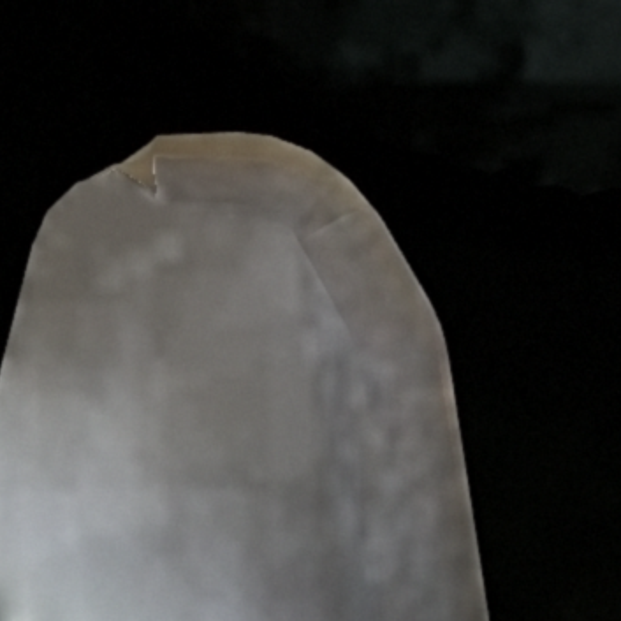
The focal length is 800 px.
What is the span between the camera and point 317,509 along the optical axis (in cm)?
8.8

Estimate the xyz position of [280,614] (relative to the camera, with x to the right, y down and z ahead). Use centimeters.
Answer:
(-0.3, 3.3, 8.6)

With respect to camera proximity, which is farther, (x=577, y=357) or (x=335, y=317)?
(x=577, y=357)

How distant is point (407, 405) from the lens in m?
0.09

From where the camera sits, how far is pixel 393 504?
0.09 meters

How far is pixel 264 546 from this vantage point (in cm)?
8.7

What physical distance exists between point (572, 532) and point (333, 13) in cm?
15.9

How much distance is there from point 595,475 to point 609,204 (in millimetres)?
83

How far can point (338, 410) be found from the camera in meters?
0.09

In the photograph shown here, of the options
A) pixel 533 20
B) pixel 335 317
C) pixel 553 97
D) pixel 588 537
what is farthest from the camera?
pixel 588 537

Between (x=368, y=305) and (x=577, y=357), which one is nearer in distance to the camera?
(x=368, y=305)

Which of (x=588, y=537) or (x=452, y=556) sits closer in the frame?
(x=452, y=556)

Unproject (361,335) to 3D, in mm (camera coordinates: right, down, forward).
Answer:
(6, 3, 91)

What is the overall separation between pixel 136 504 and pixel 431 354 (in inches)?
1.52

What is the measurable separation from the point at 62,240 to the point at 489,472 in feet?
0.58

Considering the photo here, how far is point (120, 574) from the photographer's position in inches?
3.35

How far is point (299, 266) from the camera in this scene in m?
0.09

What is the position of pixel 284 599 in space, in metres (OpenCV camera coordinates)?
(-0.003, 0.032, 0.086)

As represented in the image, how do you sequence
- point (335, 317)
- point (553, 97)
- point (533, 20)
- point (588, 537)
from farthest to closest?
point (588, 537)
point (553, 97)
point (533, 20)
point (335, 317)

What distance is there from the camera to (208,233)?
9.1 centimetres

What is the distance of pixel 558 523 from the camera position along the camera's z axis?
236 millimetres

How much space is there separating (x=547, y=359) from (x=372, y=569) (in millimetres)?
169
